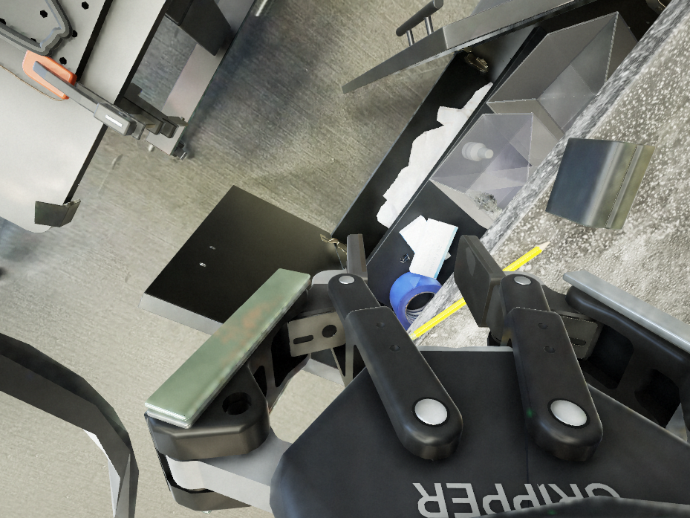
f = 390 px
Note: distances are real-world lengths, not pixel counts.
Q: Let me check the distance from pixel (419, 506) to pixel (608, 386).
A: Approx. 8 cm
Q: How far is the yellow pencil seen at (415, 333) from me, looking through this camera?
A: Approx. 41 cm
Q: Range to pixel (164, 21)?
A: Approx. 100 cm
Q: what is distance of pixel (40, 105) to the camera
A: Approx. 36 cm
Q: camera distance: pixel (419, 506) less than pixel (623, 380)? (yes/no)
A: Yes
